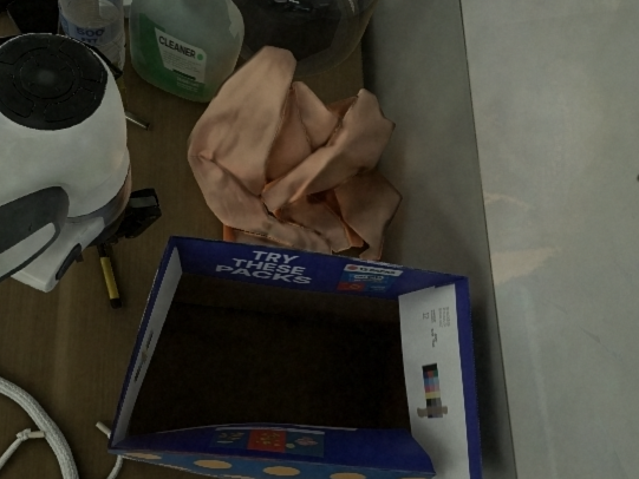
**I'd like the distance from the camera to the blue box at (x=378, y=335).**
Looks like 0.867 metres.

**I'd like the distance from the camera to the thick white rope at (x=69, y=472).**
Looks like 0.758 metres.

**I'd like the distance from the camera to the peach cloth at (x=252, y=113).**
Looks like 0.794 metres.

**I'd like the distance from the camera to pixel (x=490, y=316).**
Looks like 0.670 metres.

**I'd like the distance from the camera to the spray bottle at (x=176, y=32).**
Looks like 0.801 metres.

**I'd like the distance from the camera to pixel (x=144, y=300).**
Looks like 0.836 metres.

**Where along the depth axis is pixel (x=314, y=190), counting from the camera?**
The depth is 0.837 metres.

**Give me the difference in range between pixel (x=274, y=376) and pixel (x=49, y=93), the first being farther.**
I'd say 0.370 metres.

